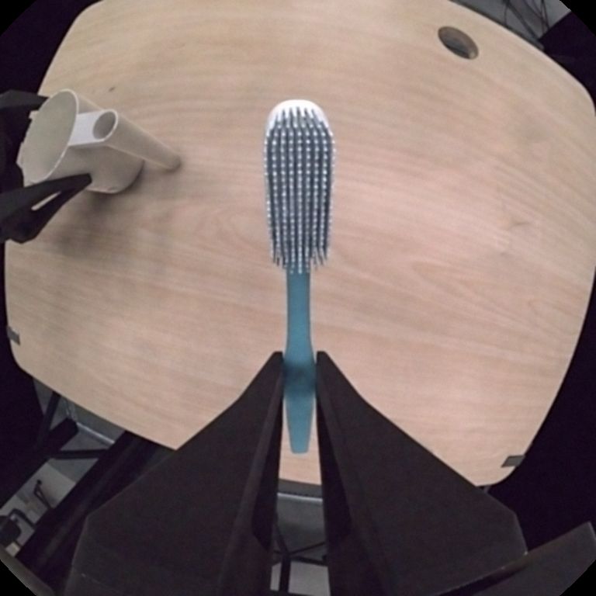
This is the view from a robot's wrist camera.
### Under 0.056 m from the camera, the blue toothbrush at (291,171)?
yep

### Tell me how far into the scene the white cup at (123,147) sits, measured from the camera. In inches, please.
about 5.2 in

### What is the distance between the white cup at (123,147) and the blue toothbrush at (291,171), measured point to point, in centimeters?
about 16.7 cm

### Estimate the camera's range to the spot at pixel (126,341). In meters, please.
about 0.241 m

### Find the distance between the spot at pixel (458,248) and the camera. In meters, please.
about 0.207 m

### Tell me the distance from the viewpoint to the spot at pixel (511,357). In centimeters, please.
about 22.3 cm

